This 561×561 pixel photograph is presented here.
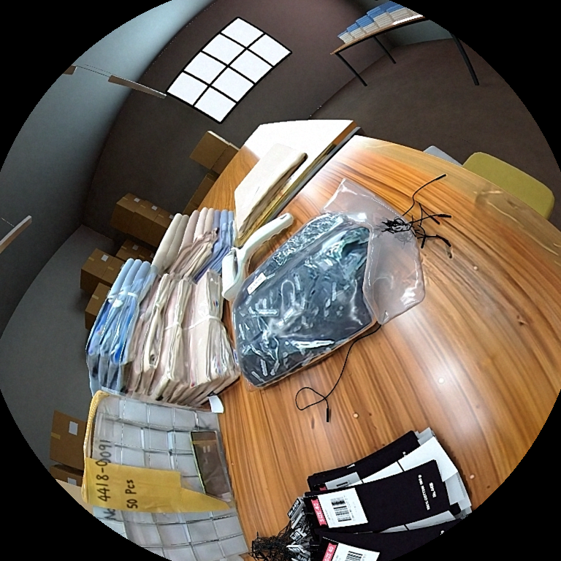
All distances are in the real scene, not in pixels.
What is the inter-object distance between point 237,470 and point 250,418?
0.098 m

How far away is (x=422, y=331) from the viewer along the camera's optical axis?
14.3 cm

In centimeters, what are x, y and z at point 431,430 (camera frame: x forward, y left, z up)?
(9.7, -11.4, -11.3)

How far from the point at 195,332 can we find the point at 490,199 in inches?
18.62

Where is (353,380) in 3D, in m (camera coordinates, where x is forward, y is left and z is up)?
(0.173, -0.069, -0.095)

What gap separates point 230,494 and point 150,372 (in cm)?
23.7

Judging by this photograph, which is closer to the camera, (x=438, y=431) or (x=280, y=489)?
(x=438, y=431)

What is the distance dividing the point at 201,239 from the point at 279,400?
1.274ft

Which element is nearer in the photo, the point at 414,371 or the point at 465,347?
the point at 465,347

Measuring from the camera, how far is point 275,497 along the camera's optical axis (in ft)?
0.505

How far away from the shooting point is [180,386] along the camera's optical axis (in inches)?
10.95

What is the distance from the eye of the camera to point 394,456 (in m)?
0.101

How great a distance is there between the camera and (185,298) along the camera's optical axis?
406 mm

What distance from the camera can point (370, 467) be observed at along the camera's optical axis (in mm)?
107

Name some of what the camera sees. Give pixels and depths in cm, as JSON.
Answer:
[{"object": "folded shirts", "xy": [104, 356], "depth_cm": 22.5}, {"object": "folded shirt", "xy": [249, 198], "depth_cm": 50.1}, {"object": "black tag", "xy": [425, 458], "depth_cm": 7.8}]

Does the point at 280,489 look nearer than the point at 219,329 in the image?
Yes

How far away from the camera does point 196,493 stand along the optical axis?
0.530 ft

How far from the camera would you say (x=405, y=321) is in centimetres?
15.9
